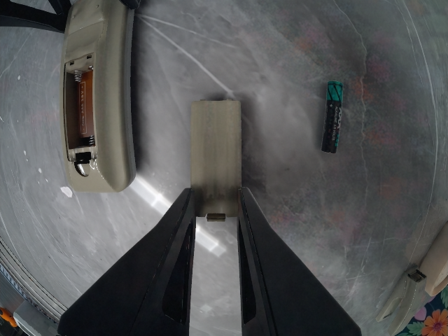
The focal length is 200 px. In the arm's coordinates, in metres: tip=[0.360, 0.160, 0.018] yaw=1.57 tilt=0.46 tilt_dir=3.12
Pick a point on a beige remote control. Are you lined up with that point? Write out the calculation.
Beige remote control: at (94, 150)
Where the gripper would land: (217, 184)
Gap right in the image: about -0.063 m
Gap up in the image: about 0.026 m
Image right, in the arm's axes = (cos(yaw), sin(yaw)) = (cos(1.57), sin(1.57)) = (0.001, 1.000)
Image up, in the arm's axes = (-sin(yaw), cos(yaw)) = (-1.000, 0.001)
Move = gap right * image right + gap up * image up = -0.063 * (0.001, 1.000) + 0.026 * (-1.000, 0.001) = (-0.026, -0.063) m
Goal = tip + move = (0.360, 0.160) + (-0.026, -0.063) = (0.334, 0.097) m
Distance to move = sqrt((-0.026)^2 + (-0.063)^2) = 0.068 m
Lined up (within 0.02 m)? 0.068 >= 0.02, so no
